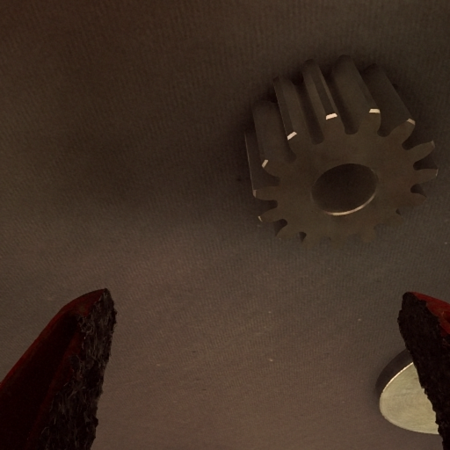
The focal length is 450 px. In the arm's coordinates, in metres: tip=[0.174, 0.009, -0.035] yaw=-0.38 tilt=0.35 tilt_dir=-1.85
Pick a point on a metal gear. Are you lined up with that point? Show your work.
Metal gear: pixel (343, 150)
Where the gripper would land: (242, 185)
Gap right in the picture: about 0.018 m
Gap up in the picture: about 0.031 m
Picture right, in the arm's axes = (cos(yaw), sin(yaw)) = (cos(-0.38), sin(-0.38)) = (0.929, -0.371)
Picture up, in the arm's axes = (-sin(yaw), cos(yaw)) = (0.371, 0.929)
Move = gap right * picture right + gap up * picture up = 0.018 * (0.929, -0.371) + 0.031 * (0.371, 0.929) = (0.028, 0.022) m
Goal = tip + move = (0.174, 0.009) + (0.028, 0.022) = (0.202, 0.031) m
Distance to move = sqrt(0.028^2 + 0.022^2) = 0.036 m
Lined up (within 0.02 m)? 0.036 >= 0.02, so no
